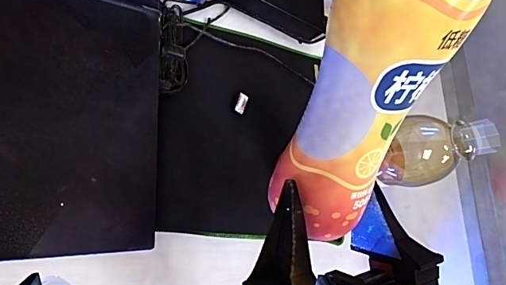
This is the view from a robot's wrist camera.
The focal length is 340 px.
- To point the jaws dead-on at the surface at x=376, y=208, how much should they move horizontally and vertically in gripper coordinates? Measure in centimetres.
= 13.3 to the right, then 6.9 down
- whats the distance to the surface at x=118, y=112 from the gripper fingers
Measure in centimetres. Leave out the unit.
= 23.5
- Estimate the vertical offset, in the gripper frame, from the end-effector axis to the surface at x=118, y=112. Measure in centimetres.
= 3.2 down
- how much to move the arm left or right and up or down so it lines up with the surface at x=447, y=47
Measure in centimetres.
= 12.0 to the right, then 5.3 up
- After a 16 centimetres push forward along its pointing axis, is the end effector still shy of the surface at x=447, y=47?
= No
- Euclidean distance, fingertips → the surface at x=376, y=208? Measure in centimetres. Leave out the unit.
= 19.7
